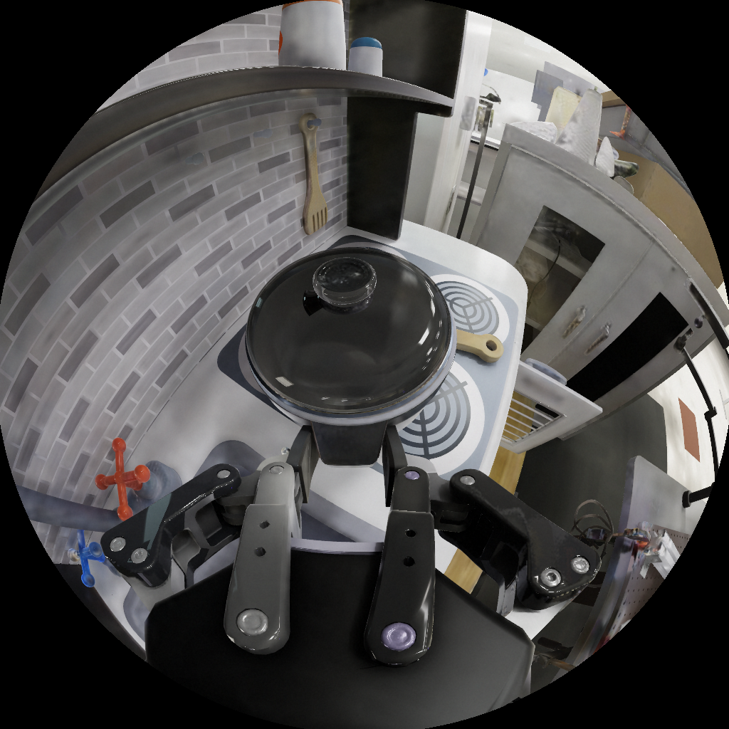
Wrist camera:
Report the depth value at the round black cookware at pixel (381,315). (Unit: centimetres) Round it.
I'd estimate 12 cm.
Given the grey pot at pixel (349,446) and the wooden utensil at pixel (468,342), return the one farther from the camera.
The farther one is the wooden utensil.
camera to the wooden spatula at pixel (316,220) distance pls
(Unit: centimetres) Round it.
Maybe 27 cm.
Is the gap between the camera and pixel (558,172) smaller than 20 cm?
no
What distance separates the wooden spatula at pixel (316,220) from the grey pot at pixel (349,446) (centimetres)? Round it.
Around 27 cm, point to point.
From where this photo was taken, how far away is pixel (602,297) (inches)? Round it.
It's roughly 19 in from the lens.
